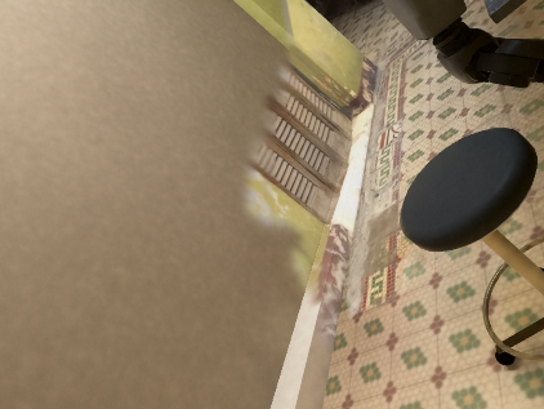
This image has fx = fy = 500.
(1) What's the distance to the black swivel stool at (442,201) from the camera position in feet? Round it.
Solution: The black swivel stool at (442,201) is at a depth of 4 ft.
(2) what is distance of the point at (473,41) to the camera
I need it in feet. Round it.
Solution: Relative to the camera, the point at (473,41) sits at a depth of 4 ft.
(3) So is the point at (504,54) further from the camera than 6.2 ft, would you say? Write 1 for yes and 0 for no.
Solution: 0
(4) I'm checking: the point at (441,40) further than 2 ft from the camera? Write 1 for yes and 0 for no.
Solution: 1
(5) For this image, determine the depth of the point at (525,275). I need it in feet. Round it.
Solution: The camera depth at the point at (525,275) is 4 ft.
